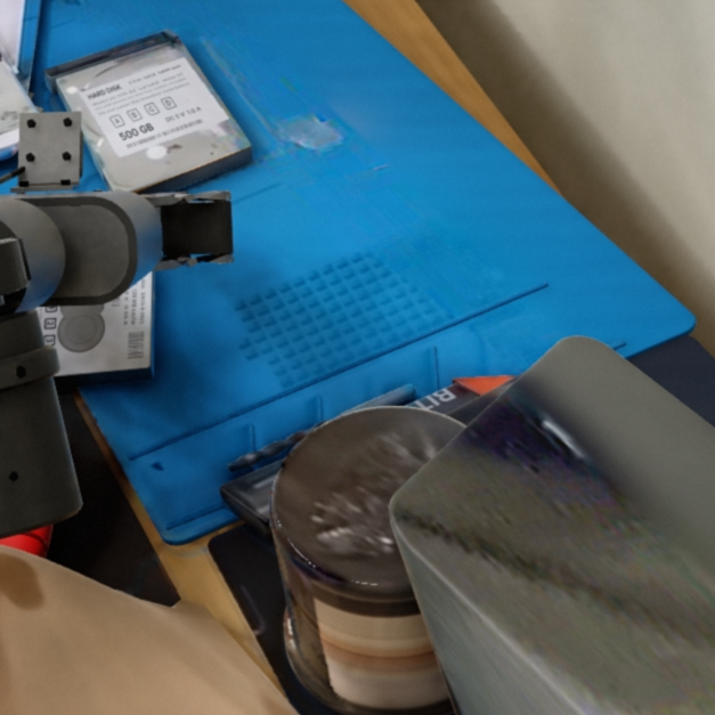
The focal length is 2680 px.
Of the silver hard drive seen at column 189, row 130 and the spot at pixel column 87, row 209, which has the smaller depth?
the spot at pixel column 87, row 209
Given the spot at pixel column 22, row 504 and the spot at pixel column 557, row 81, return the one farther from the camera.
the spot at pixel column 557, row 81
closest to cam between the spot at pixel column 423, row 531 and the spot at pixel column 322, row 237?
the spot at pixel column 423, row 531
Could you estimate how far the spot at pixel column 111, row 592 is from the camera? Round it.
112 cm
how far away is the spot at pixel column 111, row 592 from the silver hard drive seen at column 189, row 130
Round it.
31 cm
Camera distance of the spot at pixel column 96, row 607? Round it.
110 cm
